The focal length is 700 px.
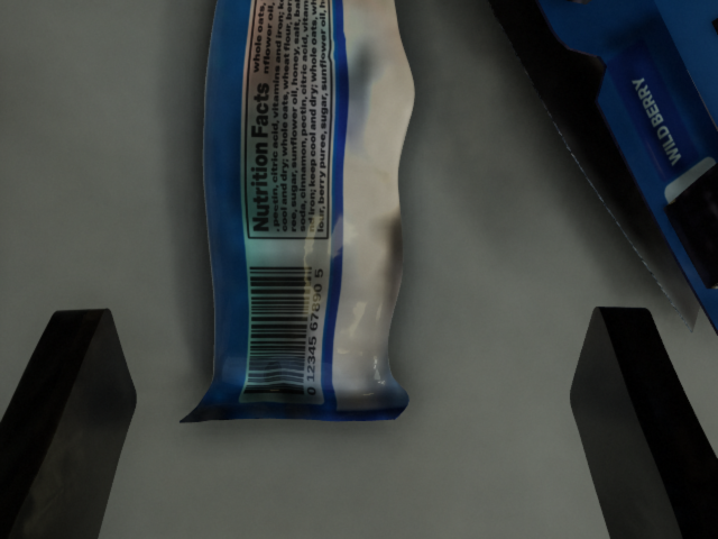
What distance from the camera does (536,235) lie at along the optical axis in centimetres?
19.1

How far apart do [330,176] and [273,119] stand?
1.8 centimetres

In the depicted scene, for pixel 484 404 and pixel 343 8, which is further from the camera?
pixel 484 404

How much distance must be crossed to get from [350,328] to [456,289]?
3.6cm

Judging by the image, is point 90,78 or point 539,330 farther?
point 539,330

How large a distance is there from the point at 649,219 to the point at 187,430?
0.442 feet

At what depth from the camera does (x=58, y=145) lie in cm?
16.3

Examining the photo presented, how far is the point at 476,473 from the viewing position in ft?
0.62

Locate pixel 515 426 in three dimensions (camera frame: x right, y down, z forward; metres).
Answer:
(0.043, 0.043, 0.190)

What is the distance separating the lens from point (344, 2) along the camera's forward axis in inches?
6.41

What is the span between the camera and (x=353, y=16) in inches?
6.42

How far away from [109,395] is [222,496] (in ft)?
0.27

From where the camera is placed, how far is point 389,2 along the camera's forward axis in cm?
16.7

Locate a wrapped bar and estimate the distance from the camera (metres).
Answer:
(304, 355), 0.164 metres

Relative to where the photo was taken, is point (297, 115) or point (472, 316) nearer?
point (297, 115)

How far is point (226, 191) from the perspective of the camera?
6.29 inches

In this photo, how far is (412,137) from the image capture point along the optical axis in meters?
0.18

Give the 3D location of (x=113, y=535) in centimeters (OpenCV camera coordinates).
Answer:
(-5.9, 6.4, 16.8)
